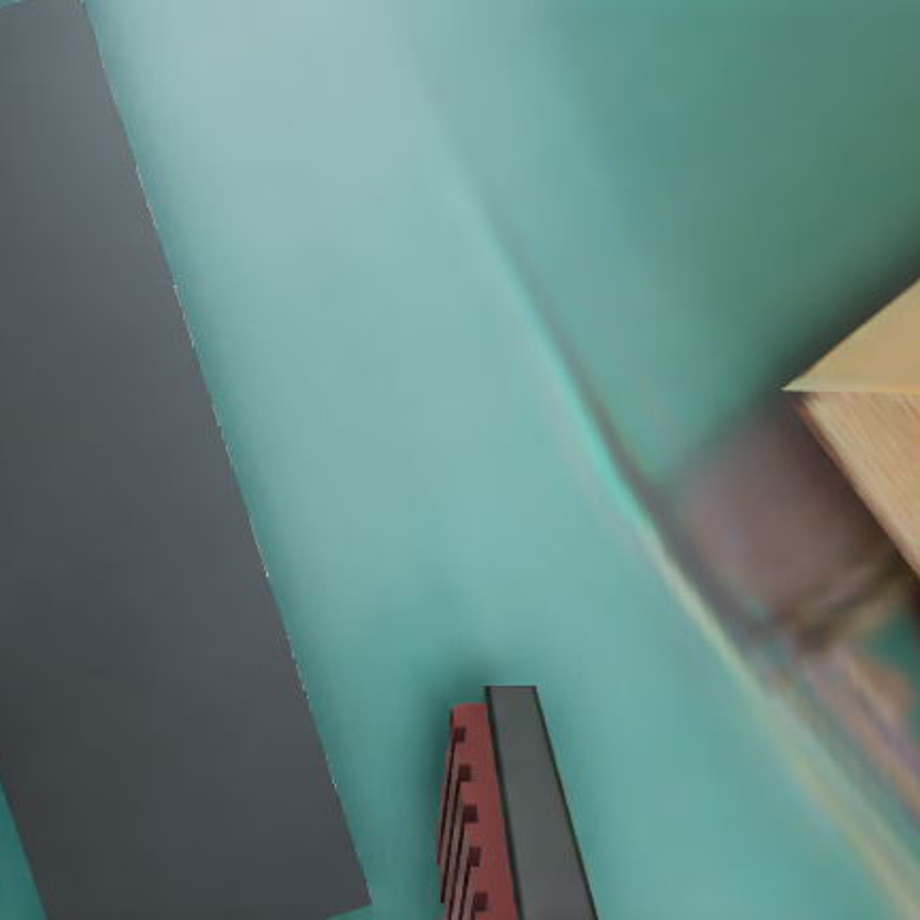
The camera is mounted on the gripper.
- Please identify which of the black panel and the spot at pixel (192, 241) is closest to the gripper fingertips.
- the black panel
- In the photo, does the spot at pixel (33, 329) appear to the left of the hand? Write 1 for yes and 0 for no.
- 1
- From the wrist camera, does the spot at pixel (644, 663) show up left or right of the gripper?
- right
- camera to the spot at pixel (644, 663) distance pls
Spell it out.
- fourteen centimetres
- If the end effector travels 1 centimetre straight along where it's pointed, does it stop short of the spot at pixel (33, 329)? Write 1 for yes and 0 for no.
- 1
